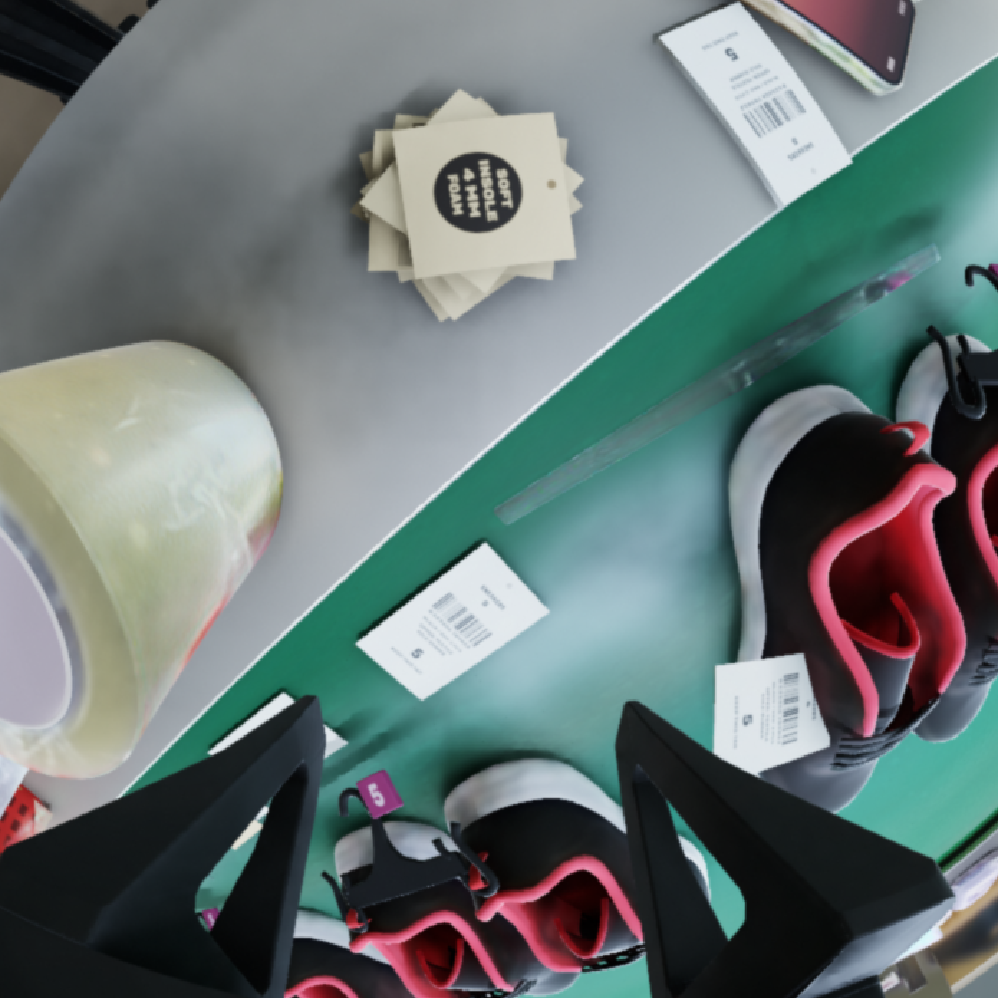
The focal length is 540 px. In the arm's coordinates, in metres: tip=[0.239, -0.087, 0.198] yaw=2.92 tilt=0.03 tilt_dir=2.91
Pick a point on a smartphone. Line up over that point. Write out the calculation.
Smartphone: pixel (883, 76)
Where the gripper would land: (464, 514)
Gap right in the image ≈ 0.163 m
Gap up in the image ≈ 0.214 m
Image right, in the arm's axes = (cos(yaw), sin(yaw)) = (cos(2.92), sin(2.92)) = (-0.976, 0.220)
Image up, in the arm's axes = (-sin(yaw), cos(yaw)) = (-0.220, -0.976)
Move = gap right * image right + gap up * image up = 0.163 * (-0.976, 0.220) + 0.214 * (-0.220, -0.976) = (-0.206, -0.173) m
Goal = tip + move = (0.239, -0.087) + (-0.206, -0.173) = (0.033, -0.260) m
Distance to move = sqrt((-0.206)^2 + (-0.173)^2) = 0.269 m
Lined up to begin with (within 0.02 m)? 0.269 >= 0.02, so no
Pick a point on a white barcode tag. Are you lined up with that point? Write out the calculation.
White barcode tag: pixel (458, 623)
Where the gripper would land: (464, 514)
Gap right in the image ≈ -0.002 m
Gap up in the image ≈ -0.052 m
Image right, in the arm's axes = (cos(yaw), sin(yaw)) = (cos(2.92), sin(2.92)) = (-0.976, 0.220)
Image up, in the arm's axes = (-sin(yaw), cos(yaw)) = (-0.220, -0.976)
Move = gap right * image right + gap up * image up = -0.002 * (-0.976, 0.220) + (-0.052) * (-0.220, -0.976) = (0.013, 0.050) m
Goal = tip + move = (0.239, -0.087) + (0.013, 0.050) = (0.252, -0.037) m
Distance to move = sqrt(0.013^2 + 0.050^2) = 0.052 m
Lined up (within 0.02 m)? 0.052 >= 0.02, so no
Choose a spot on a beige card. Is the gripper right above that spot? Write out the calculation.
Beige card: pixel (513, 200)
Where the gripper would land: (464, 514)
Gap right in the image ≈ 0.010 m
Gap up in the image ≈ 0.118 m
Image right, in the arm's axes = (cos(yaw), sin(yaw)) = (cos(2.92), sin(2.92)) = (-0.976, 0.220)
Image up, in the arm's axes = (-sin(yaw), cos(yaw)) = (-0.220, -0.976)
Move = gap right * image right + gap up * image up = 0.010 * (-0.976, 0.220) + 0.118 * (-0.220, -0.976) = (-0.036, -0.113) m
Goal = tip + move = (0.239, -0.087) + (-0.036, -0.113) = (0.203, -0.200) m
Distance to move = sqrt((-0.036)^2 + (-0.113)^2) = 0.119 m
Lined up (within 0.02 m)? 0.119 >= 0.02, so no
